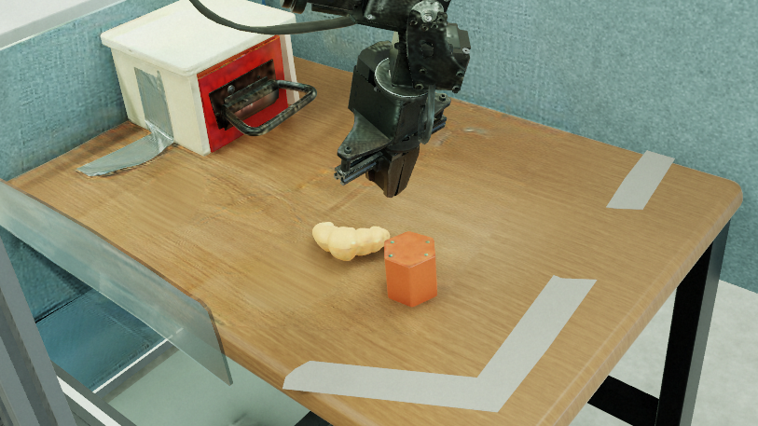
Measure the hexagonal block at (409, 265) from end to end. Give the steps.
True size ≈ 5.8 cm
Edge pixels: (407, 231), (413, 306)
Size in pixels = √((413 - 407)² + (306 - 231)²) = 75 px
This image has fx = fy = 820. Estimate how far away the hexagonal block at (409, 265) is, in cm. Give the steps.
Distance from the camera = focal length · true size / size in pixels = 820 · 5.8 / 75 = 63.4 cm
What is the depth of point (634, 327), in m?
0.59
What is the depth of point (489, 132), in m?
0.83
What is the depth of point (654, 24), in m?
0.71
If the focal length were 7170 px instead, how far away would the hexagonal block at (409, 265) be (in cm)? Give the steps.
Distance from the camera = focal length · true size / size in pixels = 7170 · 5.8 / 75 = 554.5 cm
